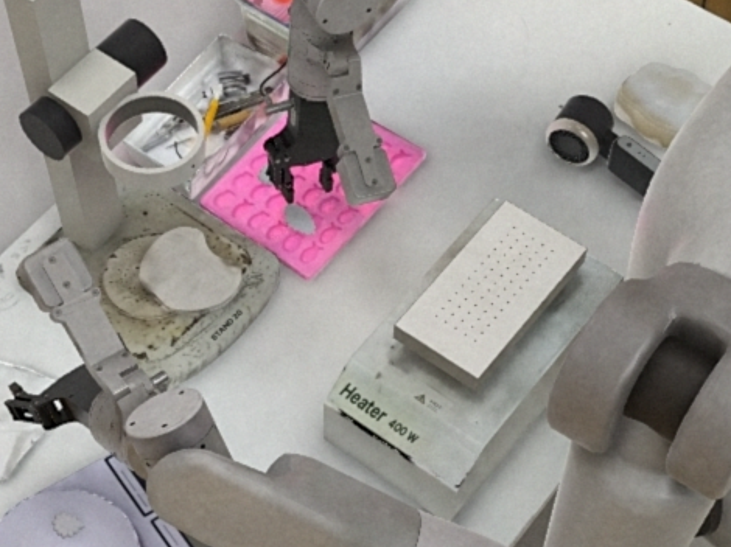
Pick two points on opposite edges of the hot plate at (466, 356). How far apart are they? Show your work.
True span: about 27.6 cm
Edges: (378, 476), (559, 231)
Apparent span = sqrt((559 - 378)^2 + (476 - 231)^2) = 305 px
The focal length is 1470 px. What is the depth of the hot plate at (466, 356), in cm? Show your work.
Depth = focal length * true span / apparent span = 1470 * 27.6 / 305 = 133.0 cm
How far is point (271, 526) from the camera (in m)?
0.996
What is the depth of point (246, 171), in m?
1.528
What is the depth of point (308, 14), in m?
1.265
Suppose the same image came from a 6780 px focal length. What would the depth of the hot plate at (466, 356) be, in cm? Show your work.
Depth = focal length * true span / apparent span = 6780 * 27.6 / 305 = 613.5 cm
